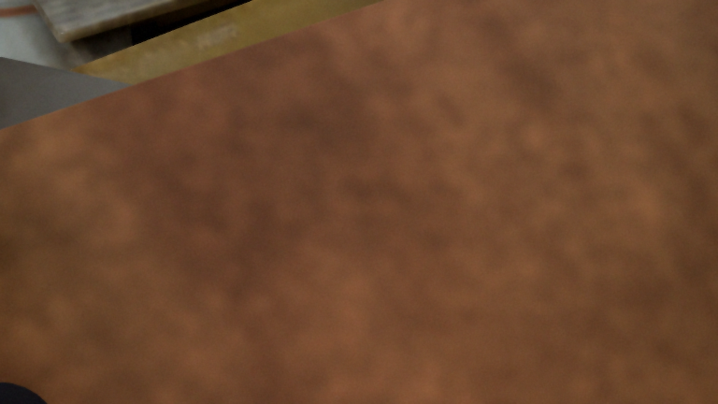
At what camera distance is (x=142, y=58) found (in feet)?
3.14

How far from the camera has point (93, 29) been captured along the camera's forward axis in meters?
0.94

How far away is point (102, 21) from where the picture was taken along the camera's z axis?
939 mm

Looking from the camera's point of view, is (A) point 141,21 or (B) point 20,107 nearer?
(B) point 20,107

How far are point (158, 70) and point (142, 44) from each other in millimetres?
17

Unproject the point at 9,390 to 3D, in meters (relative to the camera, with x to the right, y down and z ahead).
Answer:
(-0.091, 0.049, 0.481)

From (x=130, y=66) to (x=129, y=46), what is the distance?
0.066ft

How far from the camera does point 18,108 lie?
83.6 centimetres

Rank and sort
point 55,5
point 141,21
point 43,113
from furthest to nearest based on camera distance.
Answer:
point 141,21
point 55,5
point 43,113

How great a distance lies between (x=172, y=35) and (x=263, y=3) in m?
0.05

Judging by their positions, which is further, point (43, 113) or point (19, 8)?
point (19, 8)

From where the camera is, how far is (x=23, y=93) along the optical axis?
839mm

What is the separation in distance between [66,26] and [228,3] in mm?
121

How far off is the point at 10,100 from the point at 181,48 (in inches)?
5.70

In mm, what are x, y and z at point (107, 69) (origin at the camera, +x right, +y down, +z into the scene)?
(-129, -68, 951)

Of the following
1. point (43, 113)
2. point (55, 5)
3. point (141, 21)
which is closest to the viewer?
point (43, 113)

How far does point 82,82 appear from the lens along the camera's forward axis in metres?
0.84

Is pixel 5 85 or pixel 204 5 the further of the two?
pixel 204 5

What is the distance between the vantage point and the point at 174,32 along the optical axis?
96.4 cm

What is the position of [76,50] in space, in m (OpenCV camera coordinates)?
(-0.148, -0.079, 0.965)

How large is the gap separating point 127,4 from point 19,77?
4.66 inches

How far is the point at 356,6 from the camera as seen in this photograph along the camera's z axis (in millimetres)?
988

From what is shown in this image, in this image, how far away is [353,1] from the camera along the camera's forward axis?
988 millimetres
